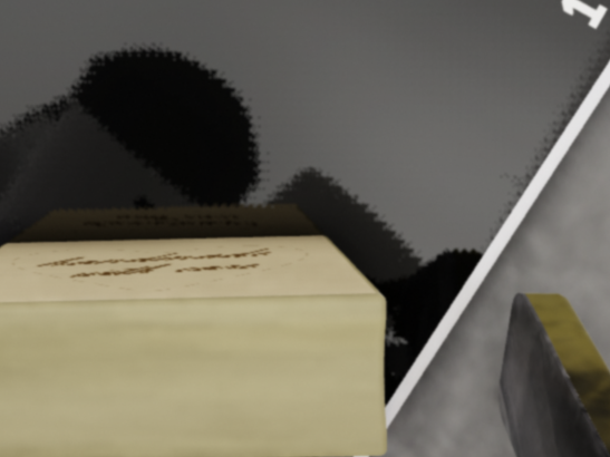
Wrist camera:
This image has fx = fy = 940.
Operator: Which object lies further away from the lens, the tan box near [174, 340] or the point at [560, 227]?
Robot: The point at [560, 227]
Operator: the camera and the point at [409, 130] less than 93mm apart? Write 1 for yes and 0 for no.
Robot: 0
Operator: In this picture, how far from the camera is the point at [268, 124]?
Robot: 149mm
Operator: Depth estimate for the point at [193, 1], please.
Robot: 145mm
Operator: Camera distance of the point at [378, 202]?
Robot: 152mm
Operator: The point at [409, 130] is how far from the tan box near [174, 340]?
Robot: 64mm
